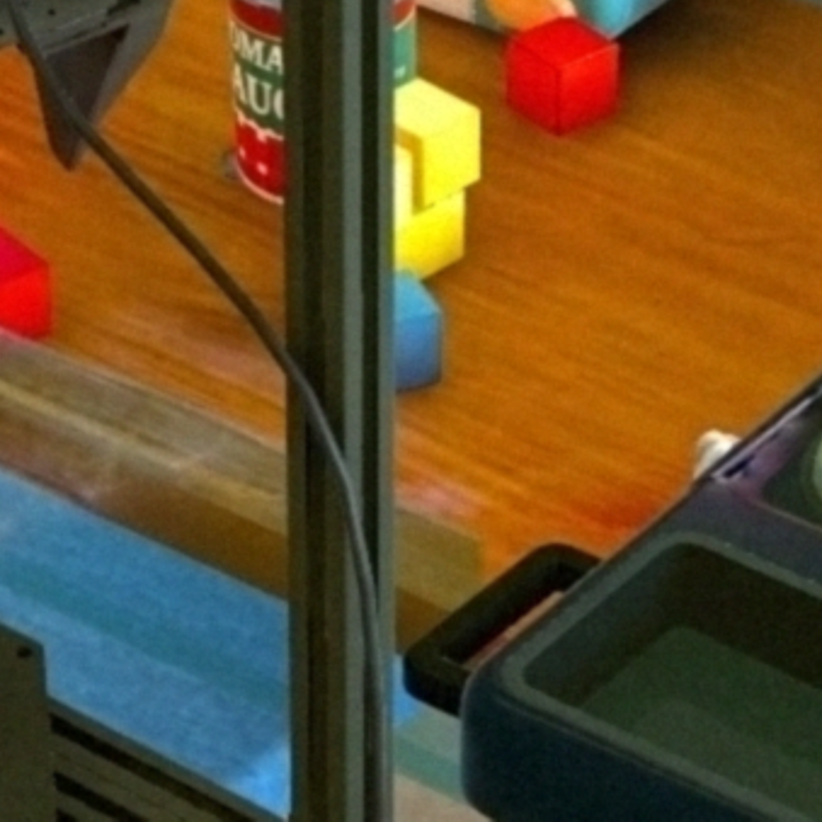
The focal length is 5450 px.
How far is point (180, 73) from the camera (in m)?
2.022
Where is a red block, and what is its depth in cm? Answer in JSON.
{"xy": [575, 76], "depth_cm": 198.6}
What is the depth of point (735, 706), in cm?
169.8
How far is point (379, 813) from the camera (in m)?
1.412
